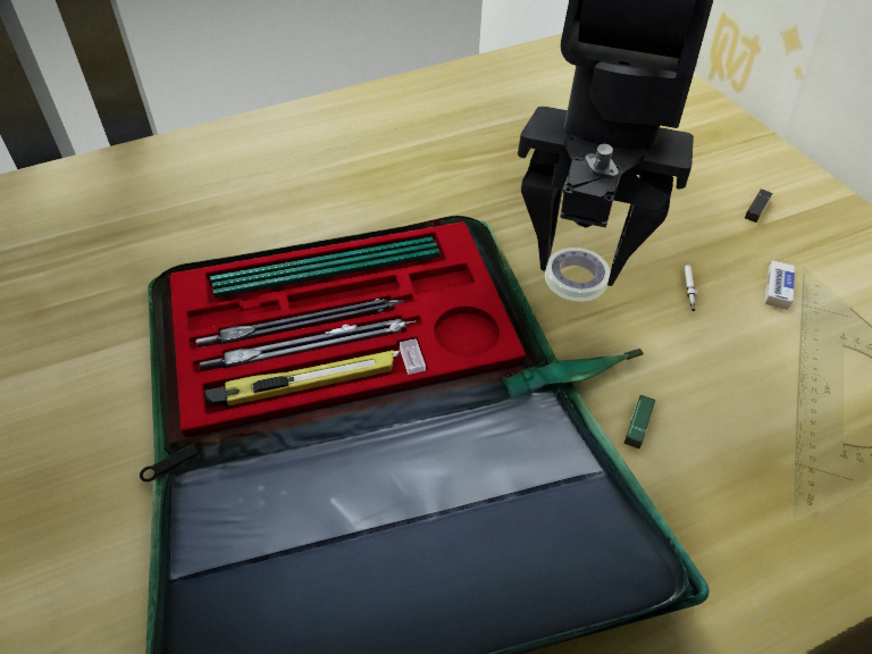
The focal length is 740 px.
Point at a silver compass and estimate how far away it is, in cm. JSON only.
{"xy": [237, 358], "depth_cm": 51.6}
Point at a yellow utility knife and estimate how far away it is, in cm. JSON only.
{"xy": [276, 386], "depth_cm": 50.0}
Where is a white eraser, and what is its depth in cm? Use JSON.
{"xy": [781, 293], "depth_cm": 57.6}
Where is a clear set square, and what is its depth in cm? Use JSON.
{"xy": [815, 484], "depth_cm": 47.4}
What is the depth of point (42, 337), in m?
0.548
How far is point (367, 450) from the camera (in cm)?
47.3
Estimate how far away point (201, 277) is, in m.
0.568
